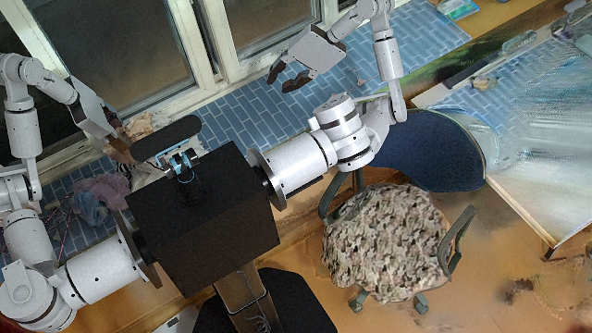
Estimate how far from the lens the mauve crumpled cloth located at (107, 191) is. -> Somewhere near 6.3ft.
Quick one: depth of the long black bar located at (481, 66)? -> It's 7.6ft away.
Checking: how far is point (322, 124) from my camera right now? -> Looks like 4.4ft.
